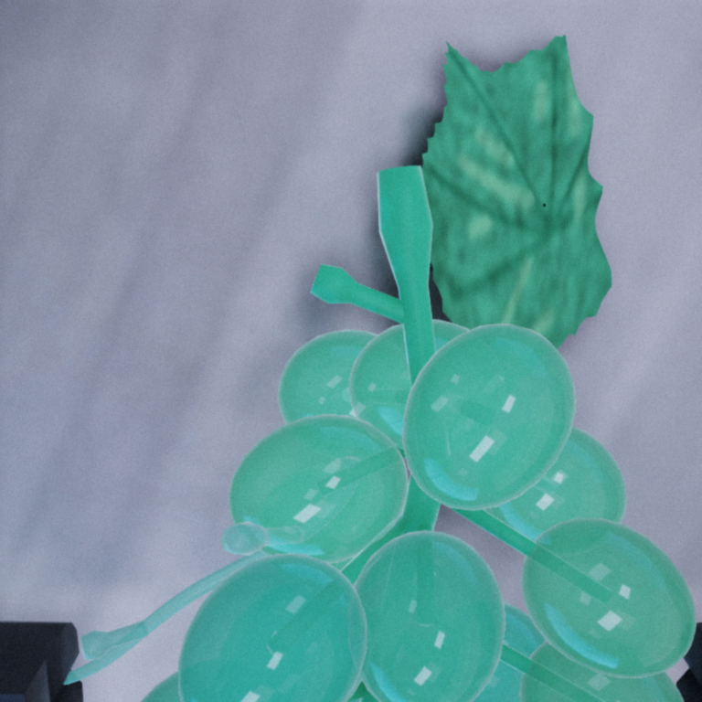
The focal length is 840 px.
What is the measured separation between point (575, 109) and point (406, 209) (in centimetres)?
3.9

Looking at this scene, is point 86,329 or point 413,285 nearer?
point 413,285

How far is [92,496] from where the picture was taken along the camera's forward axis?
13.0 centimetres

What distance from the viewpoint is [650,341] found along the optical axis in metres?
0.12

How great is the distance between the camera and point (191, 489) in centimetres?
12.9

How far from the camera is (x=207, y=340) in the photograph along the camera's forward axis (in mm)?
124

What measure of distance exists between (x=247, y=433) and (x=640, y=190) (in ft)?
0.22

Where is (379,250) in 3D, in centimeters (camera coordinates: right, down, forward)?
(0.4, -1.4, 12.0)

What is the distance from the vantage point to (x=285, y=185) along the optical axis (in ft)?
0.39

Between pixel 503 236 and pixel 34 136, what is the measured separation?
2.58 inches

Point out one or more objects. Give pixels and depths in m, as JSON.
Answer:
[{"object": "green grapes", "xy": [341, 613], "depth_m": 0.079}]

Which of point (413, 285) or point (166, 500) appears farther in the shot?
point (166, 500)

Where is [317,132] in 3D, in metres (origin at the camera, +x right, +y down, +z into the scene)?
(-0.005, -0.030, 0.116)

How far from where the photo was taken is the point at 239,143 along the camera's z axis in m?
0.12

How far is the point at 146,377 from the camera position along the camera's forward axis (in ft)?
0.41

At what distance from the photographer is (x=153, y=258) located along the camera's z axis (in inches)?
4.75

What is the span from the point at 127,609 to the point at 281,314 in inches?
2.14

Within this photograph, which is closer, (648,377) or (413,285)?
(413,285)
